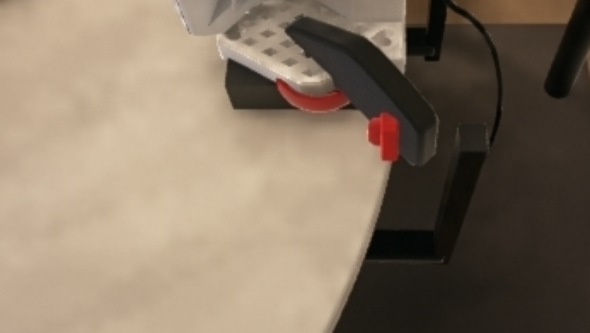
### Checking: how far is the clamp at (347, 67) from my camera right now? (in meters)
0.274

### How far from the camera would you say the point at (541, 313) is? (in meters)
0.549

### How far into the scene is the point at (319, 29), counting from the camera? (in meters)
0.285

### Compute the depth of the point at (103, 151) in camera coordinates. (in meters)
0.331

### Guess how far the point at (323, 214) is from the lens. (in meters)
0.306

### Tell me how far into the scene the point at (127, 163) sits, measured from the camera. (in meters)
0.327

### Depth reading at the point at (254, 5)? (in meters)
0.312

